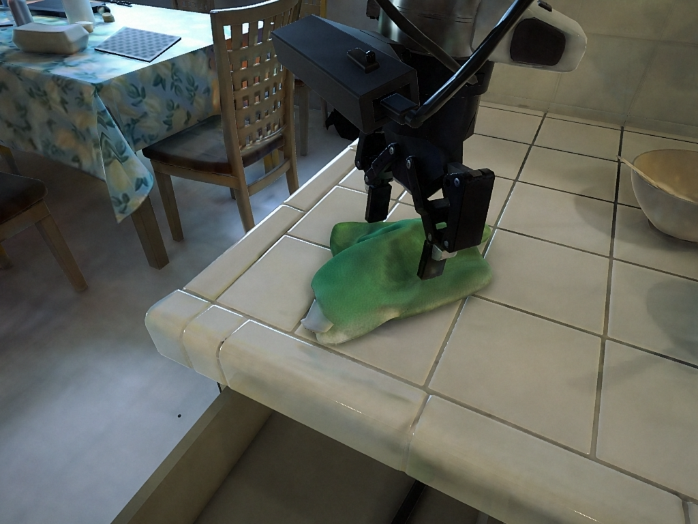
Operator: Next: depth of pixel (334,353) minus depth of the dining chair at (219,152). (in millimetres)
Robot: -1314 millimeters.
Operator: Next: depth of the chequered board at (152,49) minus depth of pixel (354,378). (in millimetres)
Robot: 1271 millimeters.
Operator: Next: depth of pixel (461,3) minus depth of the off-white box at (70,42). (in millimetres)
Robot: -1283 millimeters.
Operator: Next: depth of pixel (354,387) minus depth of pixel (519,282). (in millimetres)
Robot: -91 millimeters.
